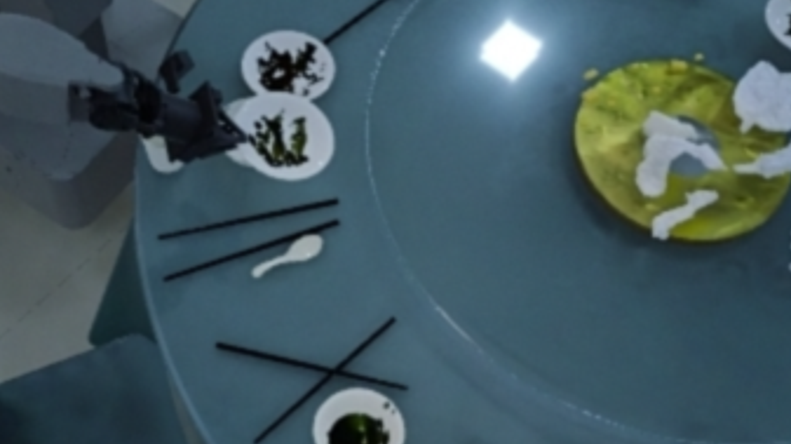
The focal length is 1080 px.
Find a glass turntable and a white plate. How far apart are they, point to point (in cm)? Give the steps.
Glass turntable: at (487, 243), depth ≈ 155.2 cm
White plate: at (282, 125), depth ≈ 153.6 cm
Difference in the image plane ≈ 33.5 cm
Depth difference = 155.2 - 153.6 = 1.6 cm
Total distance = √(difference in the image plane² + depth difference²) = √(33.5² + 1.6²) = 33.5 cm
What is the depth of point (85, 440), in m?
1.734
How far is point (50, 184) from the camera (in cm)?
220.5
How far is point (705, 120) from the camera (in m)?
1.679
